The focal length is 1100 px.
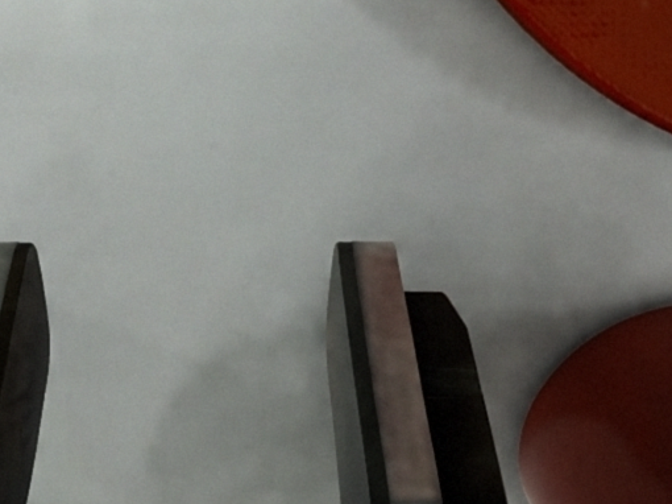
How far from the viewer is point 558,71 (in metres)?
0.248

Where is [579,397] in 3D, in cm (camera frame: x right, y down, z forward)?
(5.7, 3.4, 27.2)

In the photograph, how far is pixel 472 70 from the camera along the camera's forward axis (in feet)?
0.800

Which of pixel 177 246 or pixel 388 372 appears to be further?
pixel 177 246

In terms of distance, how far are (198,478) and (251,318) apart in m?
0.049

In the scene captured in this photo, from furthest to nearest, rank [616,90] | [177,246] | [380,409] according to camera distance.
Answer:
[177,246] > [616,90] > [380,409]

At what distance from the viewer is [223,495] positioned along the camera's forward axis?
0.290 m

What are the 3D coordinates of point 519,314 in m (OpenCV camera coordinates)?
(0.045, 0.015, 0.278)

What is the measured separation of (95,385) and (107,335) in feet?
0.048

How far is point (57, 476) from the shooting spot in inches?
10.96

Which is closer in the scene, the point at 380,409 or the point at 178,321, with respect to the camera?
the point at 380,409

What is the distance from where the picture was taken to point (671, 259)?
27.7 cm

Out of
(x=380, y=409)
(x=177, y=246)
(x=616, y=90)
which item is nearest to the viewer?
(x=380, y=409)

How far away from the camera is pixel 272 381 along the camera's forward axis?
27.5 centimetres

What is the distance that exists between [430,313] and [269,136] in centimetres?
12.4

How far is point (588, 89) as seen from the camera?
0.824ft

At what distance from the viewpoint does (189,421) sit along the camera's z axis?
27.7 cm

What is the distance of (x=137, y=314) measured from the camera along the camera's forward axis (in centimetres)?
25.9

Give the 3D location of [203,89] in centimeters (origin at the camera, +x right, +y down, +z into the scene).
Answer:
(-2.9, -3.5, 23.4)

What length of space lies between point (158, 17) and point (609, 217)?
11.8cm

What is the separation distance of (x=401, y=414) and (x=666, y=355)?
16.9 cm

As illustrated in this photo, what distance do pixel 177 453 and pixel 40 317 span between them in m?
0.158
